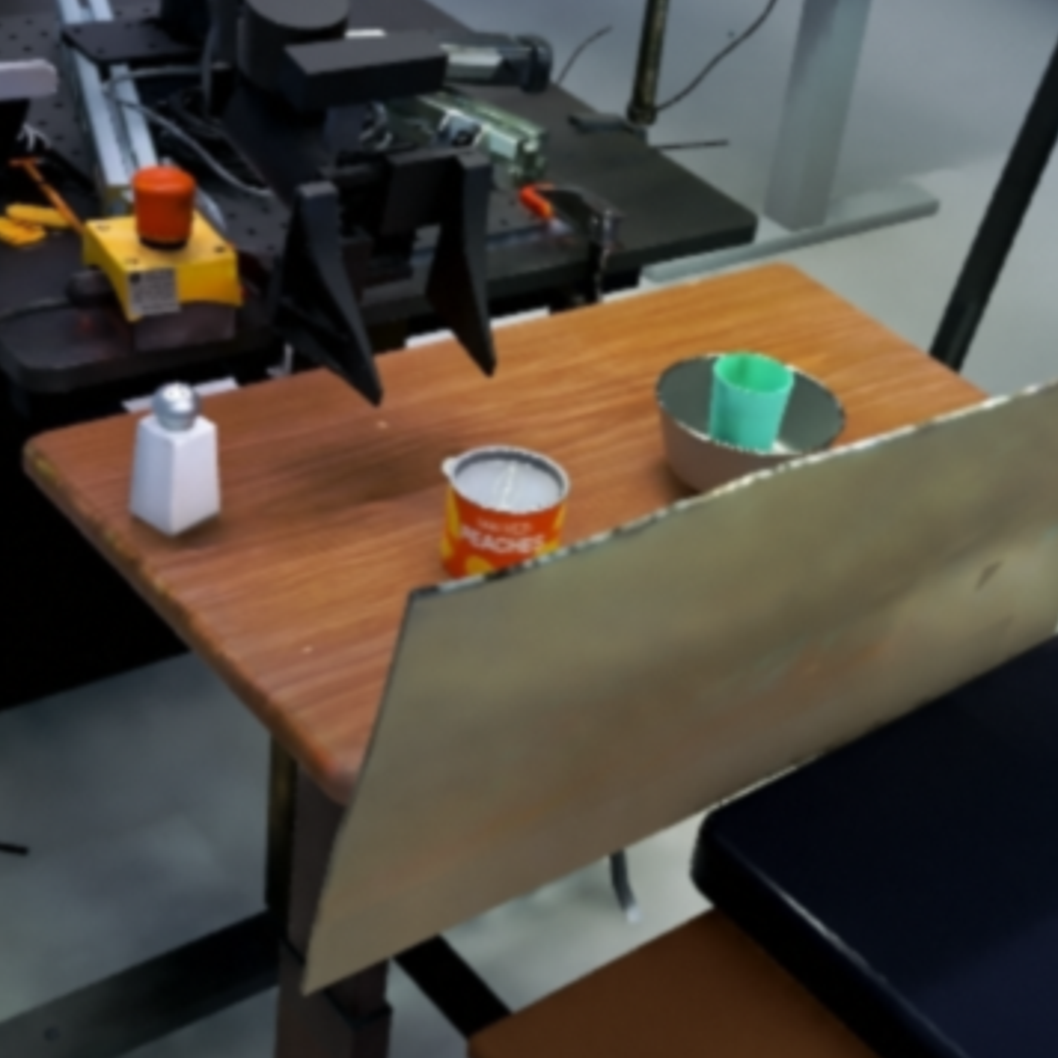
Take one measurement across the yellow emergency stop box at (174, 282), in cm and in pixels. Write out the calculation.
Real size ≈ 10.5 cm
Edges: (108, 220), (234, 338)
Apparent size = √((234 - 108)² + (338 - 220)²) = 173 px
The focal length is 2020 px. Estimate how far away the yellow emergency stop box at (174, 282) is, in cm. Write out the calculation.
Depth = focal length × real size / apparent size = 2020 × 10.5 / 173 = 122.6 cm
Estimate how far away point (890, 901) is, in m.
1.12
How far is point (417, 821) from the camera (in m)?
0.97
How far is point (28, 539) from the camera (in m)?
2.05
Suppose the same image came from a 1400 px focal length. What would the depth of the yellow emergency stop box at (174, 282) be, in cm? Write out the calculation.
Depth = focal length × real size / apparent size = 1400 × 10.5 / 173 = 85.0 cm
